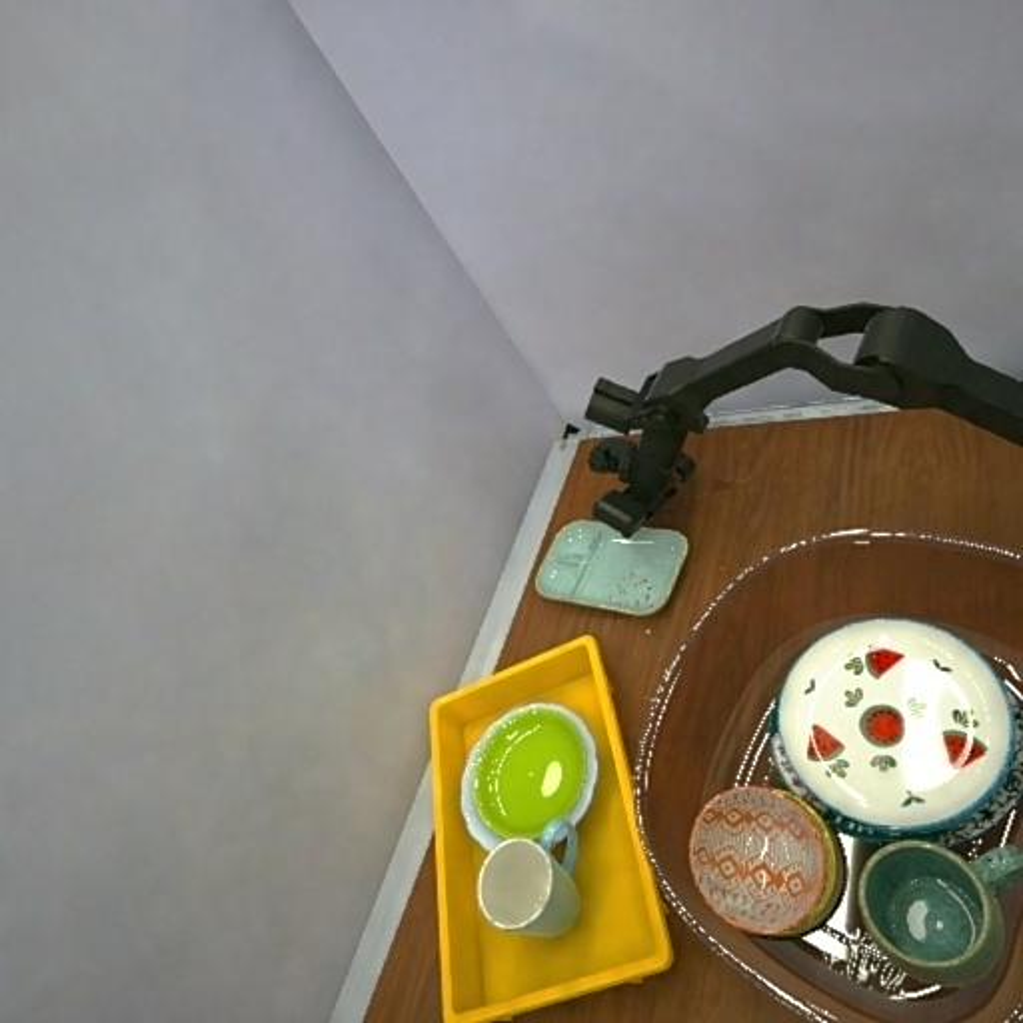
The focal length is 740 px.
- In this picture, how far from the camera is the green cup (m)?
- 0.629m
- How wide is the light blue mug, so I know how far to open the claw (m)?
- 0.100m
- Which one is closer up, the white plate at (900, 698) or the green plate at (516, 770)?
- the white plate
